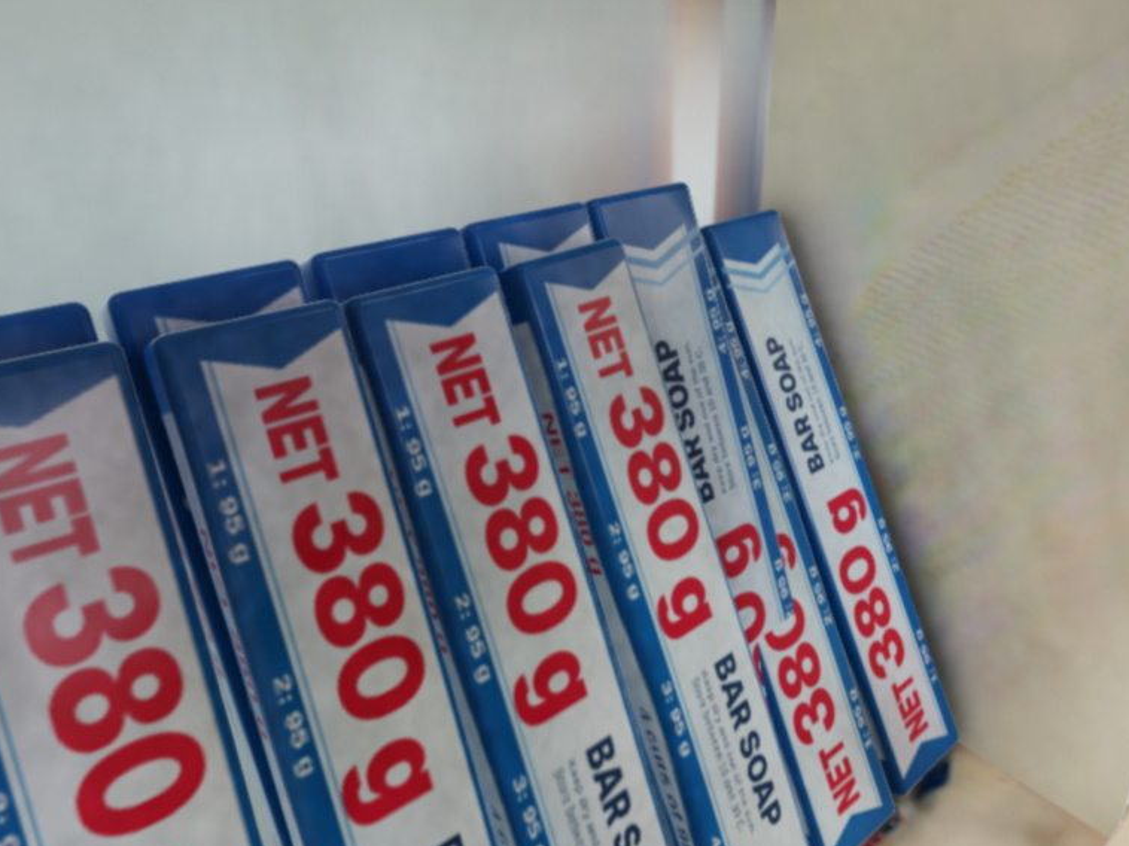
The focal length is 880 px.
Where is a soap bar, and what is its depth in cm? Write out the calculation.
Location: (365, 709)
Endpoints: (226, 625), (418, 568)
Size in pixels = √((418 − 226)² + (625 − 568)²) = 200 px
True size ≈ 6.1 cm
Distance = focal length × true size ÷ size in pixels = 880 × 6.1 ÷ 200 = 26.8 cm
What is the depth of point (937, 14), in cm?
40.7
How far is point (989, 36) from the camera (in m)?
0.39
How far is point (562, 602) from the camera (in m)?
0.33
